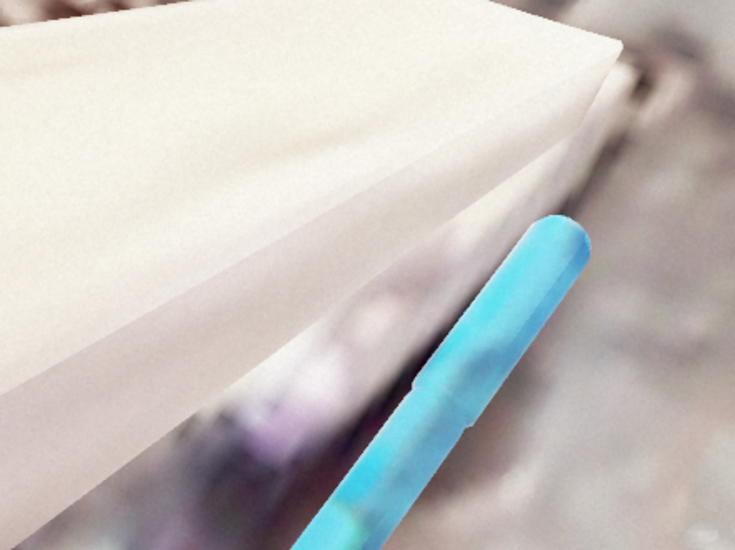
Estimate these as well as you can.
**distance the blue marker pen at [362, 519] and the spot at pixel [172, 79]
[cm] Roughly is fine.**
Approximately 7 centimeters.

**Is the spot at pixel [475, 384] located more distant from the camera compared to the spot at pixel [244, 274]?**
Yes

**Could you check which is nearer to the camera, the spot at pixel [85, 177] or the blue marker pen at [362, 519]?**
It looks like the spot at pixel [85, 177] is nearer.

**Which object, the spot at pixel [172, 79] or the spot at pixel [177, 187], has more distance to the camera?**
The spot at pixel [172, 79] sits farther back.

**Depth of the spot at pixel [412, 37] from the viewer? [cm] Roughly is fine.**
That's 15 centimeters.

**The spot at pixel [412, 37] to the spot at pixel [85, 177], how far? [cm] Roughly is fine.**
roughly 9 centimeters

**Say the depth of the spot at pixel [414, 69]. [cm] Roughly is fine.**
Close to 13 centimeters.

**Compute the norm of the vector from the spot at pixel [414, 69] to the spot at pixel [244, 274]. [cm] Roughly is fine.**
Around 7 centimeters.

